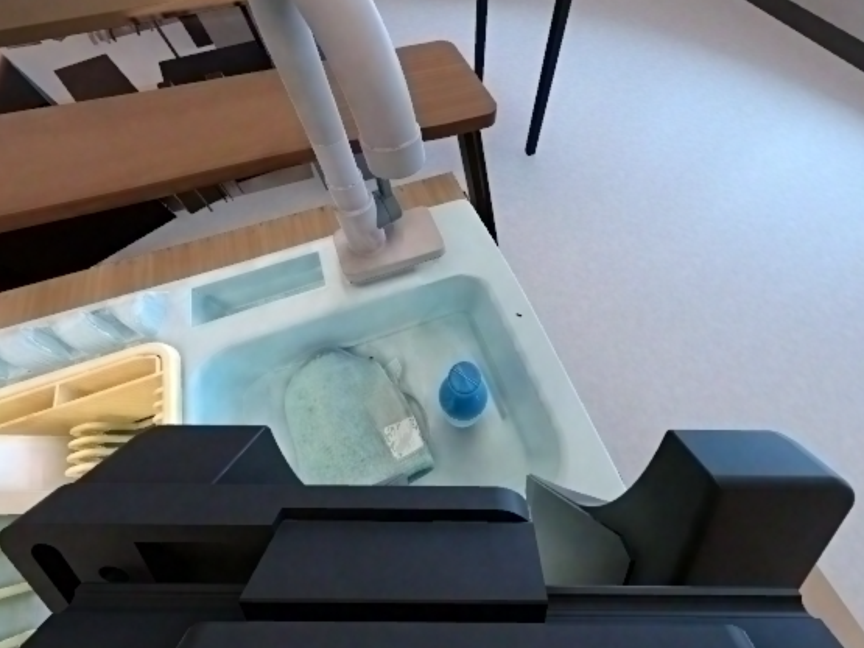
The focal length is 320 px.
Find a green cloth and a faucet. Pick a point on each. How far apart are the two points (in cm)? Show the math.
Green cloth: at (327, 390), depth ≈ 24.6 cm
Faucet: at (408, 240), depth ≈ 25.0 cm
Offset across the image ≈ 13.1 cm
Depth offset = 25.0 - 24.6 = 0.4 cm
Total distance = sqrt(offset across the image^2 + depth offset^2) = sqrt(13.1^2 + 0.4^2) = 13.1 cm
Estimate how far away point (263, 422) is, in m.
0.248
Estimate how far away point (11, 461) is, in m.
0.174
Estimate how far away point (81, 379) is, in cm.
20.0
